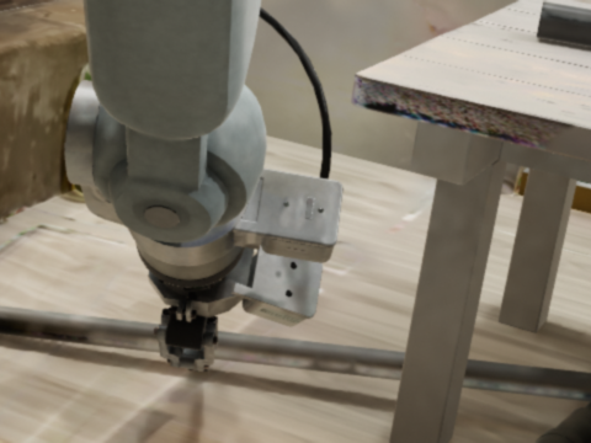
- Give the 3D distance separating the surface at (117, 46) and the surface at (563, 227). (Unit: inches)
= 26.4
- What's the z-distance of the surface at (265, 187) from the camera in inches?
= 31.1
- Which of the surface at (525, 176) and the surface at (117, 46) is at the front, depth-wise?
= surface at (117, 46)
- What's the distance between the surface at (216, 196) and the surface at (265, 187) in inches?
= 3.3
- Identify the one closer to the camera: the surface at (393, 105) or the surface at (563, 227).
= surface at (393, 105)
- Check if the surface at (288, 303) is closer to camera than the surface at (216, 196). Yes or no?
= No
- What distance separates the surface at (288, 303) from the surface at (393, 105) in inches?
= 6.1
